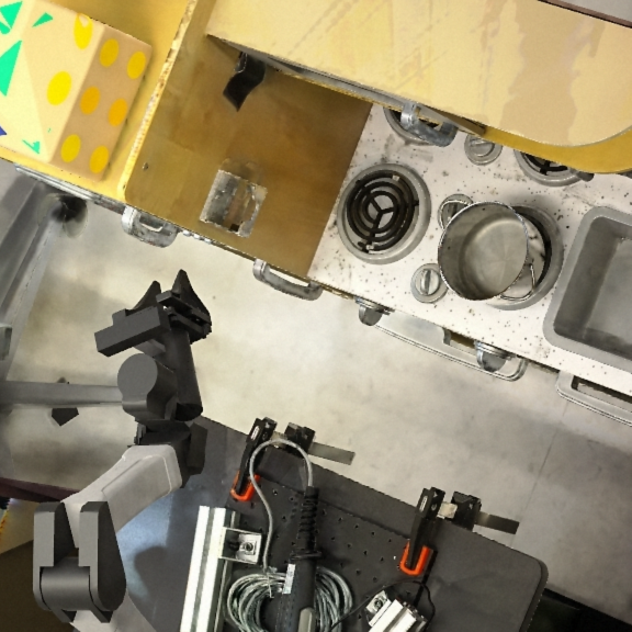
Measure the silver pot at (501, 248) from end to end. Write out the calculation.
True span: about 13.6 cm
Opposite edges: (438, 248), (545, 256)
Span in pixels = sqrt((545 - 438)^2 + (256 - 248)^2) = 107 px
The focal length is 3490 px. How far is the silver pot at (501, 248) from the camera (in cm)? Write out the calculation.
Distance = focal length * true span / span in pixels = 3490 * 13.6 / 107 = 443.6 cm
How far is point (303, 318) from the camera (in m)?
5.255
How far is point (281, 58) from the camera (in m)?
4.199
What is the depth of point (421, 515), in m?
4.228
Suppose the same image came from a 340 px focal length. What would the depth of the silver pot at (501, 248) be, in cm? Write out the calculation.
Distance = focal length * true span / span in pixels = 340 * 13.6 / 107 = 43.2 cm
